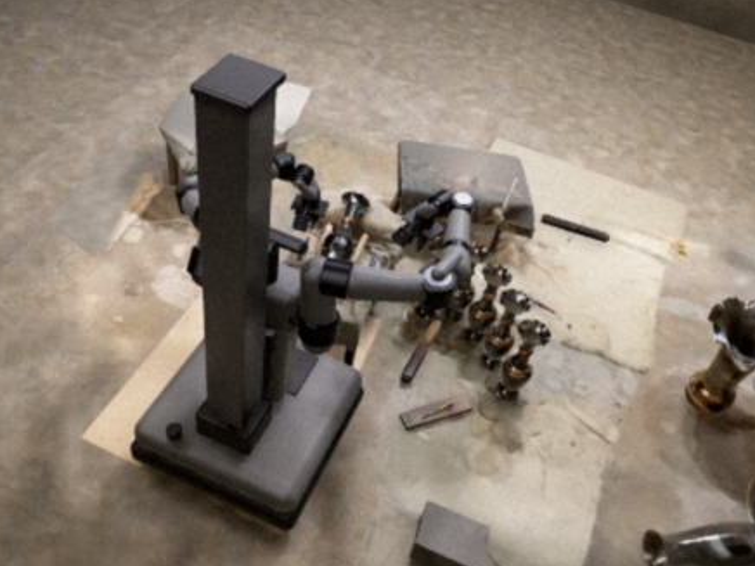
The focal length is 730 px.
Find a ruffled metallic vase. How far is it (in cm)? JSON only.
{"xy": [707, 393], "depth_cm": 235.0}
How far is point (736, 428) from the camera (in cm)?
238.1
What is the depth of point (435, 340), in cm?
246.2
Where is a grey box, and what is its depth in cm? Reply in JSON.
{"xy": [433, 542], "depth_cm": 186.5}
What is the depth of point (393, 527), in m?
1.982
